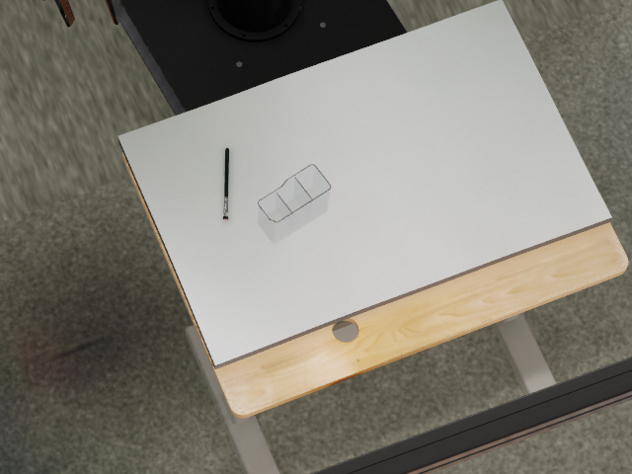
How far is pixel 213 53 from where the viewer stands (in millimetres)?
4914

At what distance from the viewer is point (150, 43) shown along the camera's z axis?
4.916 meters

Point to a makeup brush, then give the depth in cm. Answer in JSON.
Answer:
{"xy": [226, 175], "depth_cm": 449.5}

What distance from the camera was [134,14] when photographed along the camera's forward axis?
4942 millimetres

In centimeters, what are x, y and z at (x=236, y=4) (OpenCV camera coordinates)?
(-16.0, -46.7, 483.8)

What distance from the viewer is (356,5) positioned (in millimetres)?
4974

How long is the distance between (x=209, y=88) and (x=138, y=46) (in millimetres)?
228

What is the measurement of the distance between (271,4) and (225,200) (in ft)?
1.774

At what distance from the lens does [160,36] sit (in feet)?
16.157

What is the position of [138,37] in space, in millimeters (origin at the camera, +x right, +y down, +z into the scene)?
(-370, -417, 5030)

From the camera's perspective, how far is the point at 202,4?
4.959m

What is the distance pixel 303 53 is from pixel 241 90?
0.153 meters

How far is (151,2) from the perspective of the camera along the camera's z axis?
4955 millimetres

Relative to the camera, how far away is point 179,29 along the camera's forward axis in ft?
16.185

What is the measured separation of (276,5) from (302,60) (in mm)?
139
